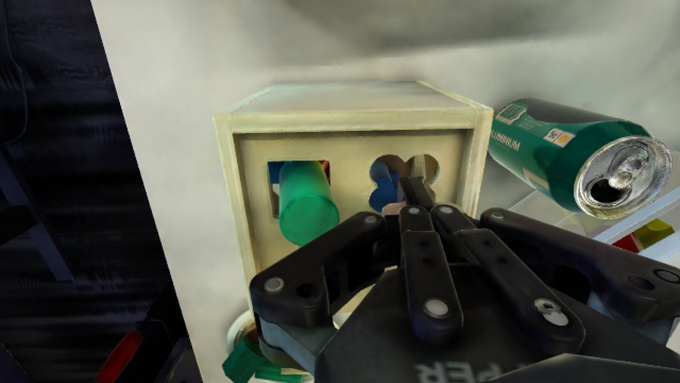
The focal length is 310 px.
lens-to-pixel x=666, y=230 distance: 12.0 in
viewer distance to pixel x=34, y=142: 42.5 in
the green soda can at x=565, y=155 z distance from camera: 7.6 in
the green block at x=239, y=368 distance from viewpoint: 14.6 in
